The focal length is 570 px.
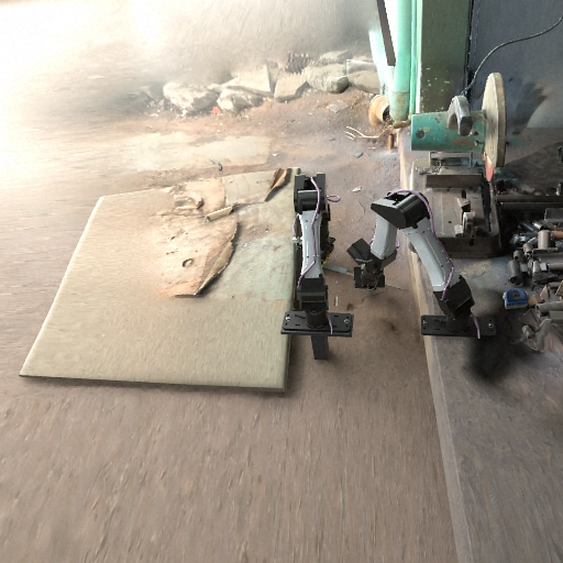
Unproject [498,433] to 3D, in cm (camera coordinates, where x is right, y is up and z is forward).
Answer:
(51.6, -36.2, 135.4)

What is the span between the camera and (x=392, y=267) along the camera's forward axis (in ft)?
6.638

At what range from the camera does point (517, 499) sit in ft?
4.056

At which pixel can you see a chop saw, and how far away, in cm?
(438, 128), 174.0 cm

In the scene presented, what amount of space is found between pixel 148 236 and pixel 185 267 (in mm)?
283

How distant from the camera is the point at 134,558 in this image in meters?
1.403

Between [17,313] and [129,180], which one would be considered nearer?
[17,313]

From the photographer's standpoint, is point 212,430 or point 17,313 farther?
point 17,313

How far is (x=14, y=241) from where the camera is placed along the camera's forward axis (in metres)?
2.481

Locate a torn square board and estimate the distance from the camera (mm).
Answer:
[192, 297], 2003 mm

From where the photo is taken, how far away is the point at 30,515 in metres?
1.527

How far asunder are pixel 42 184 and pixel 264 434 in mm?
1887

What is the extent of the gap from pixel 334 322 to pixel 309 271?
0.179 metres

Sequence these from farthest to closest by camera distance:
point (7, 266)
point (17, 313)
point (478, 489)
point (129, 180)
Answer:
1. point (129, 180)
2. point (7, 266)
3. point (17, 313)
4. point (478, 489)

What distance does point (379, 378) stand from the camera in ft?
5.567

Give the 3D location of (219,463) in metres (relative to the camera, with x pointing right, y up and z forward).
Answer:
(-0.170, -0.497, 1.558)

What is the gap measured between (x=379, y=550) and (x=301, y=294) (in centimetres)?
67.5

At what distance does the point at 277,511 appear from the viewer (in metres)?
1.436

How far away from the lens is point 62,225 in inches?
98.97
